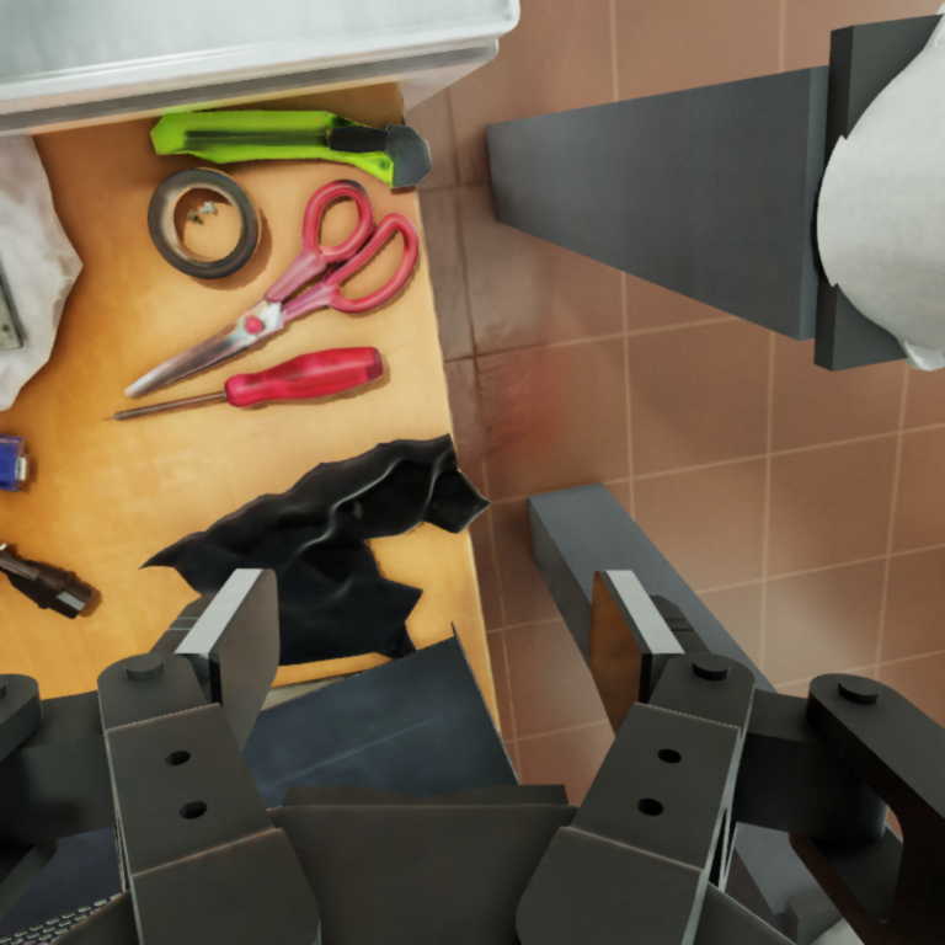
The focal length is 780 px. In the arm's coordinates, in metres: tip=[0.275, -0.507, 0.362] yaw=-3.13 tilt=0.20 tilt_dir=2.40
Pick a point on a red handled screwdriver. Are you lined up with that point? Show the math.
Red handled screwdriver: at (363, 363)
Going straight down, the gripper lands at: (360, 301)
Error right in the image ≈ 0.001 m
Error up in the image ≈ -0.034 m
Image right, in the arm's axes = (cos(yaw), sin(yaw)) = (cos(-3.13), sin(-3.13)) = (-1.000, -0.012)
Image up, in the arm's axes = (-sin(yaw), cos(yaw)) = (0.012, -1.000)
Move = error right * image right + error up * image up = 0.001 * (-1.000, -0.012) + (-0.034) * (0.012, -1.000) = (-0.001, 0.034) m
Target = tip + move = (0.275, -0.507) + (-0.001, 0.034) = (0.274, -0.473) m
Distance to move = sqrt((-0.001)^2 + 0.034^2) = 0.034 m
Lined up (within 0.02 m)? 0.034 >= 0.02, so no
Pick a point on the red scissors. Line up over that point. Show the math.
Red scissors: at (251, 322)
Going straight down, the gripper lands at: (360, 301)
Error right in the image ≈ -0.065 m
Error up in the image ≈ -0.012 m
Image right, in the arm's axes = (cos(yaw), sin(yaw)) = (cos(-3.13), sin(-3.13)) = (-1.000, -0.012)
Image up, in the arm's axes = (-sin(yaw), cos(yaw)) = (0.012, -1.000)
Move = error right * image right + error up * image up = -0.065 * (-1.000, -0.012) + (-0.012) * (0.012, -1.000) = (0.065, 0.013) m
Target = tip + move = (0.275, -0.507) + (0.065, 0.013) = (0.340, -0.494) m
Distance to move = sqrt(0.065^2 + 0.013^2) = 0.066 m
Lined up before the move (within 0.02 m)? 0.066 >= 0.02, so no
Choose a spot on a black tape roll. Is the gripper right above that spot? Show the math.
Black tape roll: at (203, 177)
Going straight down, the gripper lands at: (360, 301)
Error right in the image ≈ -0.083 m
Error up in the image ≈ 0.071 m
Image right, in the arm's axes = (cos(yaw), sin(yaw)) = (cos(-3.13), sin(-3.13)) = (-1.000, -0.012)
Image up, in the arm's axes = (-sin(yaw), cos(yaw)) = (0.012, -1.000)
Move = error right * image right + error up * image up = -0.083 * (-1.000, -0.012) + 0.071 * (0.012, -1.000) = (0.084, -0.070) m
Target = tip + move = (0.275, -0.507) + (0.084, -0.070) = (0.359, -0.577) m
Distance to move = sqrt(0.084^2 + (-0.070)^2) = 0.109 m
Lined up (within 0.02 m)? 0.109 >= 0.02, so no
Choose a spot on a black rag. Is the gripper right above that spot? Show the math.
Black rag: at (329, 591)
Going straight down, the gripper lands at: (360, 301)
Error right in the image ≈ -0.027 m
Error up in the image ≈ -0.191 m
Image right, in the arm's axes = (cos(yaw), sin(yaw)) = (cos(-3.13), sin(-3.13)) = (-1.000, -0.012)
Image up, in the arm's axes = (-sin(yaw), cos(yaw)) = (0.012, -1.000)
Move = error right * image right + error up * image up = -0.027 * (-1.000, -0.012) + (-0.191) * (0.012, -1.000) = (0.025, 0.191) m
Target = tip + move = (0.275, -0.507) + (0.025, 0.191) = (0.300, -0.316) m
Distance to move = sqrt(0.025^2 + 0.191^2) = 0.193 m
Lined up (within 0.02 m)? 0.193 >= 0.02, so no
